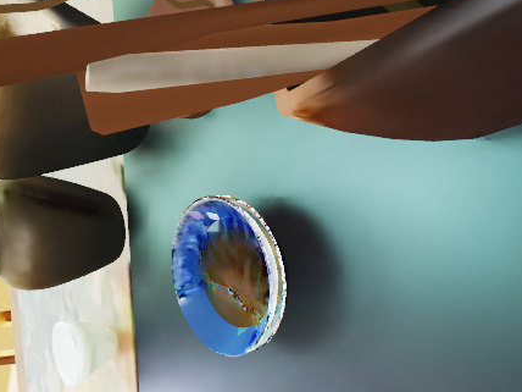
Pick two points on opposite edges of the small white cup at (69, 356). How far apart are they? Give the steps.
Real size ≈ 5.4 cm
Edges: (63, 321), (75, 384)
Size in pixels = sqrt((75 - 63)^2 + (384 - 321)^2) = 64 px
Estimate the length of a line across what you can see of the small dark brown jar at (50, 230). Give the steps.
Real size ≈ 9.1 cm
Edges: (3, 236), (124, 223)
Size in pixels = sqrt((124 - 3)^2 + (236 - 223)^2) = 122 px
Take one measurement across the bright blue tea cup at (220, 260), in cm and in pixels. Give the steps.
Real size ≈ 8.3 cm
Edges: (205, 196), (244, 353)
Size in pixels = sqrt((244 - 205)^2 + (353 - 196)^2) = 162 px
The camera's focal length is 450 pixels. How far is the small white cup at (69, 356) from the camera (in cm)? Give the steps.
Distance from the camera = focal length * real size / size in pixels = 450 * 5.4 / 64 = 38.0 cm
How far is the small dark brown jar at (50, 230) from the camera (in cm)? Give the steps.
Distance from the camera = focal length * real size / size in pixels = 450 * 9.1 / 122 = 33.6 cm
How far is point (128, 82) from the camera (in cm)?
7.8
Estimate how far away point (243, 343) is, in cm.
23.3
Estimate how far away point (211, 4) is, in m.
0.246
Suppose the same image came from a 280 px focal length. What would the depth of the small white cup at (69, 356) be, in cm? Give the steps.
Distance from the camera = focal length * real size / size in pixels = 280 * 5.4 / 64 = 23.6 cm
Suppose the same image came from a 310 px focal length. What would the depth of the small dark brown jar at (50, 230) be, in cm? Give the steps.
Distance from the camera = focal length * real size / size in pixels = 310 * 9.1 / 122 = 23.1 cm
